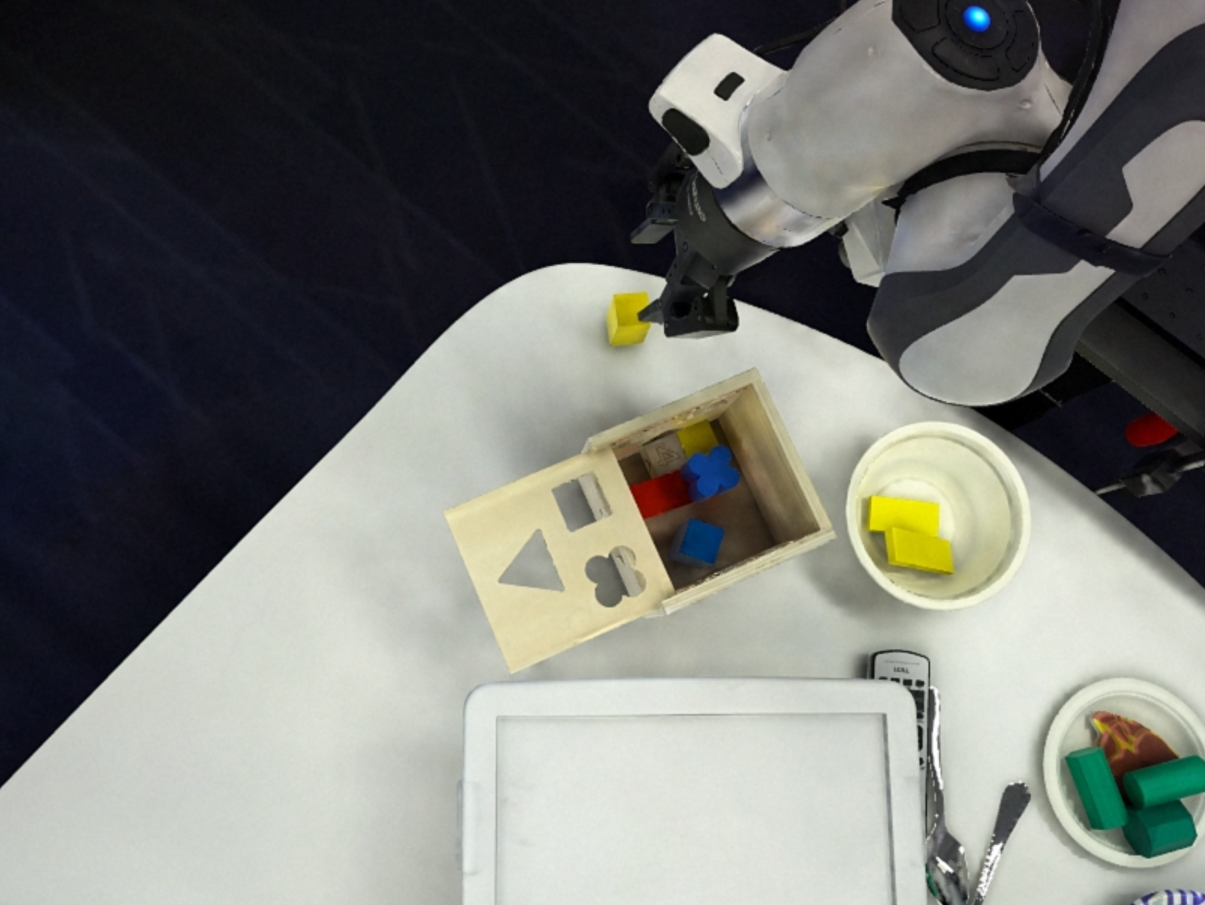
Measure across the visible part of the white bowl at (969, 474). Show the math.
Real span: about 15.5 cm
Opposite edges: (939, 420), (939, 609)
Apparent span = 609 - 420 = 189 px
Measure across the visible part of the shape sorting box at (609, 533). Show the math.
Real span: about 25.6 cm
Opposite edges: (476, 591), (797, 453)
Apparent span = sqrt((797 - 476)^2 + (591 - 453)^2) = 349 px
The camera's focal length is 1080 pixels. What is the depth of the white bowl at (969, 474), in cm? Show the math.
Depth = focal length * real span / apparent span = 1080 * 15.5 / 189 = 88.6 cm
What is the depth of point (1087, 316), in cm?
49.2
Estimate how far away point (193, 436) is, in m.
1.663
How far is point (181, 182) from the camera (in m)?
1.735
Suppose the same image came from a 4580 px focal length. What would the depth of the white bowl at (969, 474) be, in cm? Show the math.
Depth = focal length * real span / apparent span = 4580 * 15.5 / 189 = 375.6 cm
